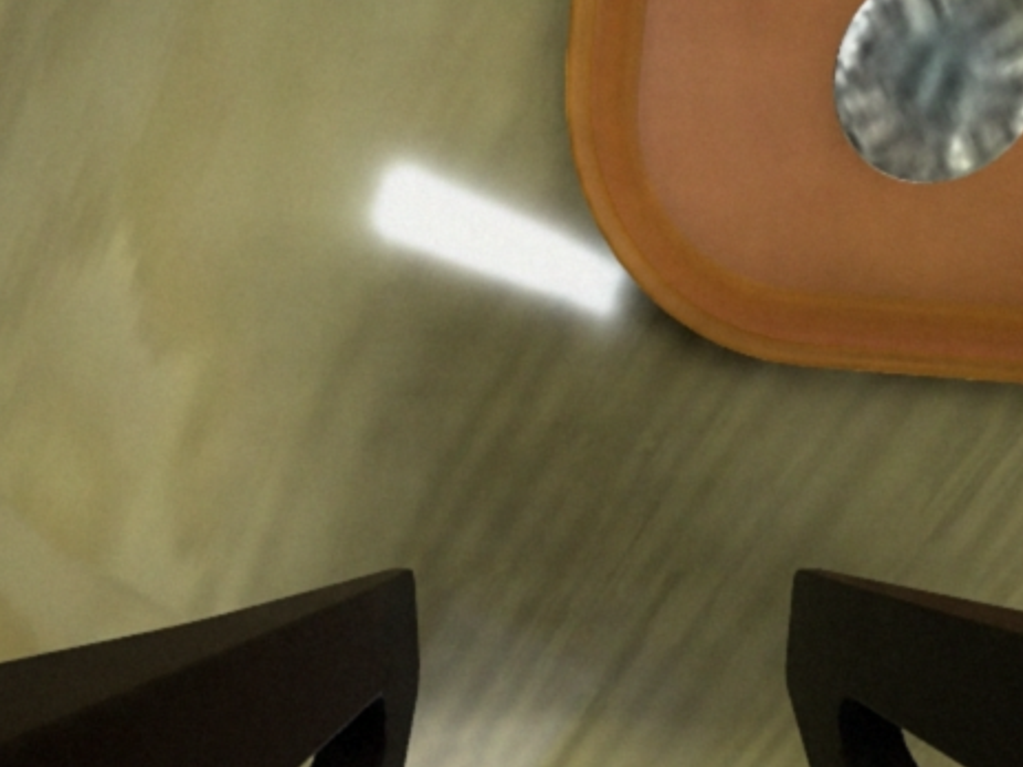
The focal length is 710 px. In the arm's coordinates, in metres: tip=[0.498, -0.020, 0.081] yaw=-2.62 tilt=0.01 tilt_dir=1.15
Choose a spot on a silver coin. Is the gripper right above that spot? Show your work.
Silver coin: at (946, 67)
Where the gripper would land: (594, 525)
Gap right in the picture ≈ 0.041 m
Gap up in the picture ≈ 0.062 m
Picture right, in the arm's axes = (cos(yaw), sin(yaw)) = (cos(-2.62), sin(-2.62)) = (-0.867, -0.498)
Picture up, in the arm's axes = (-sin(yaw), cos(yaw)) = (0.498, -0.867)
Move = gap right × picture right + gap up × picture up = 0.041 × (-0.867, -0.498) + 0.062 × (0.498, -0.867) = (-0.005, -0.074) m
Goal = tip + move = (0.498, -0.020) + (-0.005, -0.074) = (0.493, -0.094) m
Distance to move = √((-0.005)² + (-0.074)²) = 0.074 m
Lined up (within 0.02 m)? 0.074 ≥ 0.02, so no
